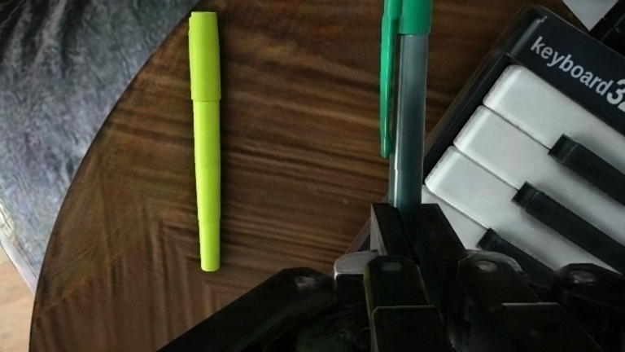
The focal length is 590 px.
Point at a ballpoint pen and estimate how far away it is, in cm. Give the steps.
Pixel: (407, 138)
Endpoints: (381, 121), (424, 123)
Size in pixels = sqrt((424 - 381)^2 + (123 - 121)^2) = 43 px
True size: about 1.2 cm
Depth = focal length * true size / size in pixels = 590 * 1.2 / 43 = 16.5 cm
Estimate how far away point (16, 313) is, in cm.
133.7
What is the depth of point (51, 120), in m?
0.746
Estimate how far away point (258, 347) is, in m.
0.103
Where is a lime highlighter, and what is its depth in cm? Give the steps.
Pixel: (202, 117)
Endpoints: (206, 101), (211, 271)
Size in pixels = sqrt((211 - 206)^2 + (271 - 101)^2) = 170 px
True size: about 7.7 cm
Depth = focal length * true size / size in pixels = 590 * 7.7 / 170 = 26.7 cm
